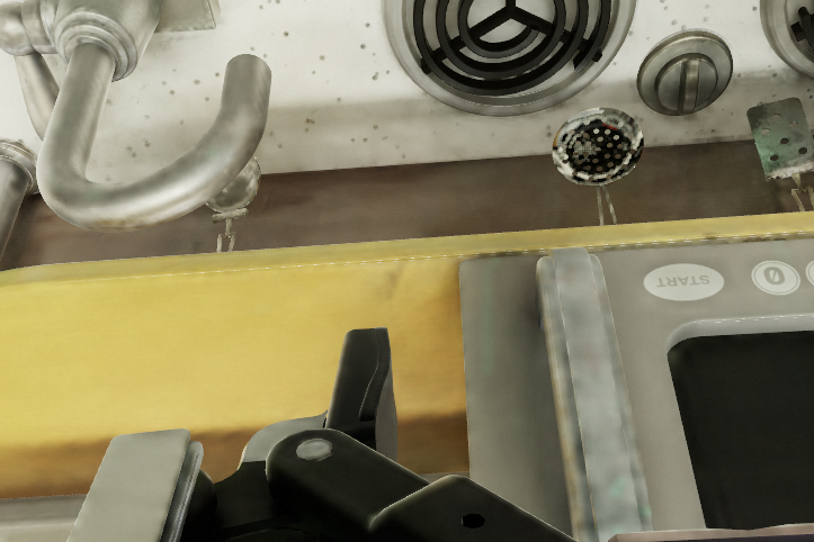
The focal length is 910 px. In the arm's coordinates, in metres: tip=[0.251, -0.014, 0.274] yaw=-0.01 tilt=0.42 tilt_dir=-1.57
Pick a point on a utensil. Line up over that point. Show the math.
Utensil: at (579, 128)
Where the gripper would land: above the image
Offset right in the image ~ 0.038 m
Offset up in the image ~ -0.172 m
Image right, in the arm's axes = (cos(yaw), sin(yaw)) = (cos(-0.01), sin(-0.01)) = (1.000, -0.010)
Image up, in the arm's axes = (-sin(yaw), cos(yaw)) = (0.010, 1.000)
Move = offset right * image right + offset up * image up = 0.038 * (1.000, -0.010) + (-0.172) * (0.010, 1.000) = (0.036, -0.172) m
Target = tip + move = (0.251, -0.014) + (0.036, -0.172) = (0.287, -0.186) m
Length of the move = sqrt(0.036**2 + (-0.172)**2) = 0.176 m
Lined up already (within 0.02 m)? 0.176 >= 0.02, so no
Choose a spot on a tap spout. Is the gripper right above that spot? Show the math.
Tap spout: at (249, 88)
Where the gripper would land: above the image
Offset right in the image ~ -0.109 m
Offset up in the image ~ -0.080 m
Image right, in the arm's axes = (cos(yaw), sin(yaw)) = (cos(-0.01), sin(-0.01)) = (1.000, -0.010)
Image up, in the arm's axes = (-sin(yaw), cos(yaw)) = (0.010, 1.000)
Move = offset right * image right + offset up * image up = -0.109 * (1.000, -0.010) + (-0.080) * (0.010, 1.000) = (-0.110, -0.079) m
Target = tip + move = (0.251, -0.014) + (-0.110, -0.079) = (0.141, -0.093) m
Length of the move = sqrt((-0.110)**2 + (-0.079)**2) = 0.135 m
Lined up (within 0.02 m)? 0.135 >= 0.02, so no
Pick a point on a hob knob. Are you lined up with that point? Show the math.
Hob knob: at (691, 71)
Where the gripper would land: above the image
Offset right in the image ~ 0.105 m
Offset up in the image ~ -0.171 m
Image right, in the arm's axes = (cos(yaw), sin(yaw)) = (cos(-0.01), sin(-0.01)) = (1.000, -0.010)
Image up, in the arm's axes = (-sin(yaw), cos(yaw)) = (0.010, 1.000)
Move = offset right * image right + offset up * image up = 0.105 * (1.000, -0.010) + (-0.171) * (0.010, 1.000) = (0.103, -0.172) m
Target = tip + move = (0.251, -0.014) + (0.103, -0.172) = (0.354, -0.186) m
Length of the move = sqrt(0.103**2 + (-0.172)**2) = 0.200 m
Lined up (within 0.02 m)? 0.200 >= 0.02, so no
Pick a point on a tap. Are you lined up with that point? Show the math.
Tap: at (17, 27)
Where the gripper would land: above the image
Offset right in the image ~ -0.234 m
Offset up in the image ~ -0.099 m
Image right, in the arm's axes = (cos(yaw), sin(yaw)) = (cos(-0.01), sin(-0.01)) = (1.000, -0.010)
Image up, in the arm's axes = (-sin(yaw), cos(yaw)) = (0.010, 1.000)
Move = offset right * image right + offset up * image up = -0.234 * (1.000, -0.010) + (-0.099) * (0.010, 1.000) = (-0.235, -0.097) m
Target = tip + move = (0.251, -0.014) + (-0.235, -0.097) = (0.016, -0.111) m
Length of the move = sqrt((-0.235)**2 + (-0.097)**2) = 0.254 m
Lined up (within 0.02 m)? 0.254 >= 0.02, so no
